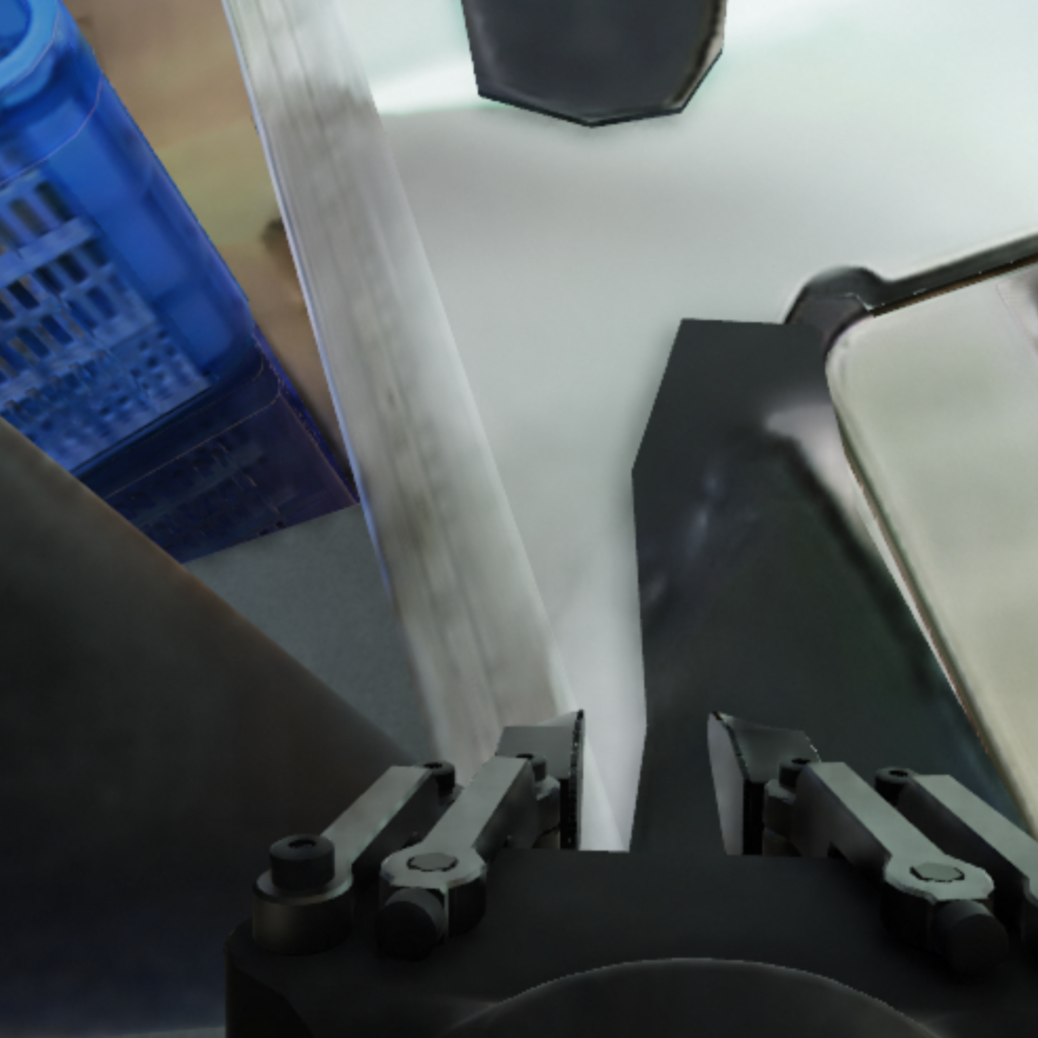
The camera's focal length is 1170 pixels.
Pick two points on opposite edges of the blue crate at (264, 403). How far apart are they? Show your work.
Actual span ≈ 16.3 cm
Opposite edges: (158, 534), (307, 412)
Span in the image = √((307 - 158)² + (534 - 412)²) = 193 px
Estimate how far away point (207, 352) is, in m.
0.809
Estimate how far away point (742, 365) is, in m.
0.299
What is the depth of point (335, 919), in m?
0.116
